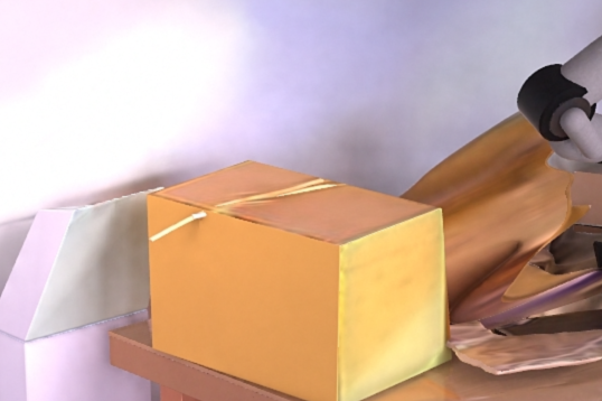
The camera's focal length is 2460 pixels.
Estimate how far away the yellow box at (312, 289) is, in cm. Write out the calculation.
Real span ≈ 44.1 cm
Endpoints: (148, 249), (449, 324)
Span in pixels = √((449 - 148)² + (324 - 249)²) = 310 px
Distance from the camera = focal length × real span / span in pixels = 2460 × 44.1 / 310 = 350.0 cm
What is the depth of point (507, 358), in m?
3.39
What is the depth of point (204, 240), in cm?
347.0
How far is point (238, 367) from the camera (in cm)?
346.3
